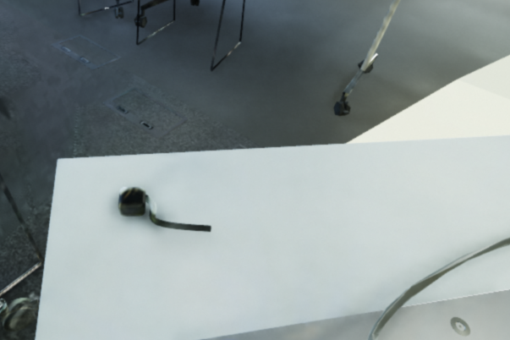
The width of the black plug located at (x=133, y=202) is 2 cm.
